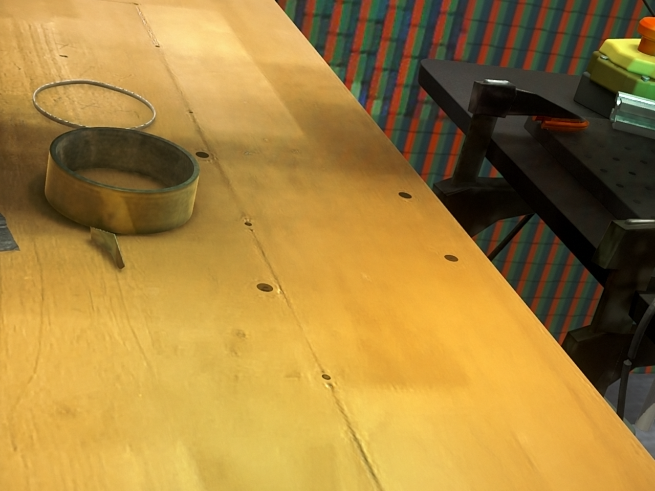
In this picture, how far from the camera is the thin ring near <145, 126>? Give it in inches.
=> ~28.6 inches
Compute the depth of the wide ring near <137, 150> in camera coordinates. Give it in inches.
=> ~25.9 inches
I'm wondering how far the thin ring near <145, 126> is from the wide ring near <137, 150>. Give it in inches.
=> ~2.8 inches
